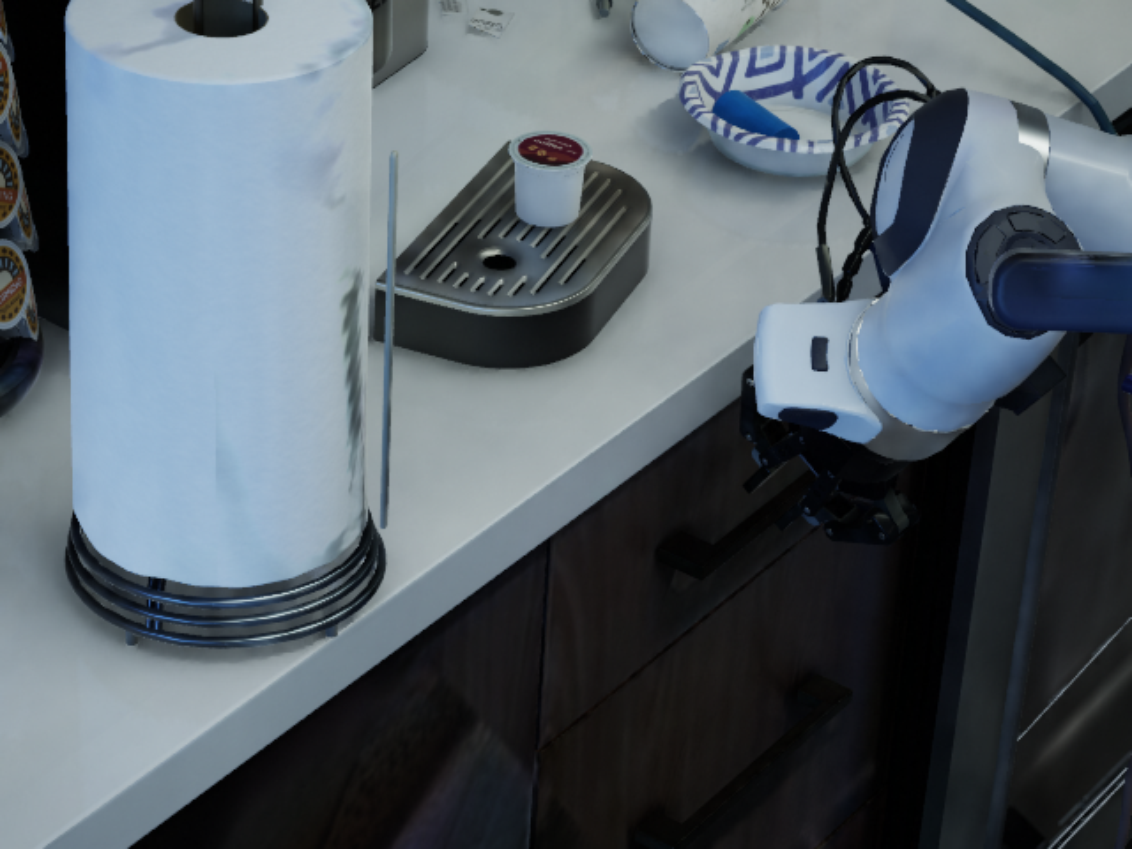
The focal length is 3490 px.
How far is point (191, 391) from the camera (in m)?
1.71
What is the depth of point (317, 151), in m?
1.67
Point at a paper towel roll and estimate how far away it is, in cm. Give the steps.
Location: (227, 213)
Opposite edges: (69, 293), (367, 293)
Span in pixels = 367 − 69 = 298 px
Real span ≈ 14.7 cm
Distance = focal length × real span / span in pixels = 3490 × 14.7 / 298 = 172.2 cm
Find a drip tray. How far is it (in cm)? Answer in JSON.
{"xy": [458, 340], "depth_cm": 203.5}
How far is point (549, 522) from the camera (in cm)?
196.1
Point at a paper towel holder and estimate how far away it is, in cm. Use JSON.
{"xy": [372, 542], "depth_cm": 184.6}
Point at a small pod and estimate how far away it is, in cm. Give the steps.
Location: (536, 195)
Opposite edges: (550, 130), (550, 225)
Span in pixels = 225 − 130 = 95 px
Real span ≈ 5.9 cm
Distance = focal length × real span / span in pixels = 3490 × 5.9 / 95 = 216.7 cm
